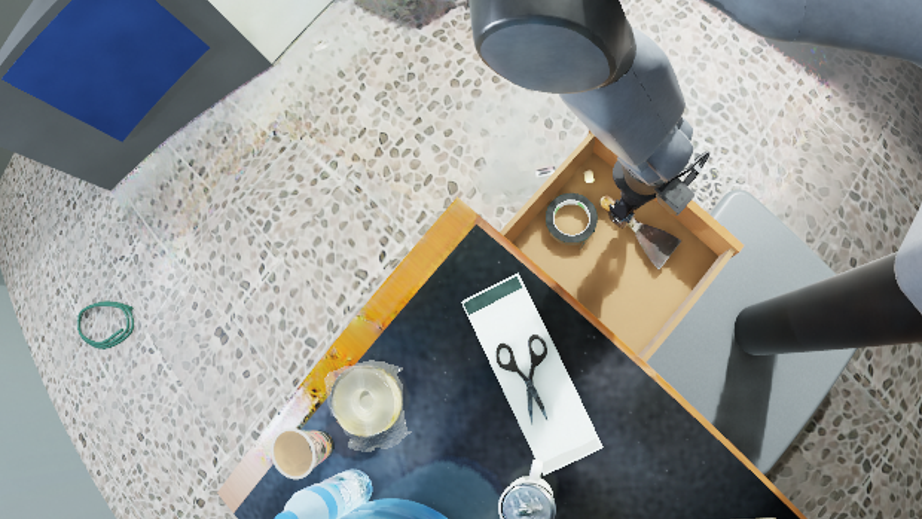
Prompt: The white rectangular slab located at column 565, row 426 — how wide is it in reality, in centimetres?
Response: 9.9 cm

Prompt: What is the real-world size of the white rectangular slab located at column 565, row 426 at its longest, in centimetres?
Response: 29.7 cm

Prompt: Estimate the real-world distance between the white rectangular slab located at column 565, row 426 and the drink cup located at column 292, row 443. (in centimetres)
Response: 41.3 cm

